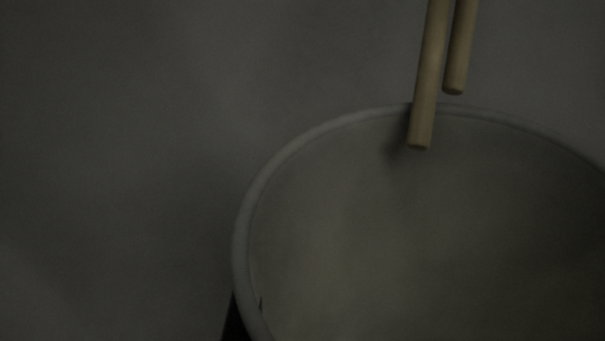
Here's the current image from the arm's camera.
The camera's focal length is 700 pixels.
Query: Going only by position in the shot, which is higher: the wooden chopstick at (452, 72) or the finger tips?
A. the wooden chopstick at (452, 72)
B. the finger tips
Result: A
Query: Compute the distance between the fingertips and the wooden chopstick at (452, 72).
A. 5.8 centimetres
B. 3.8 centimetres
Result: A
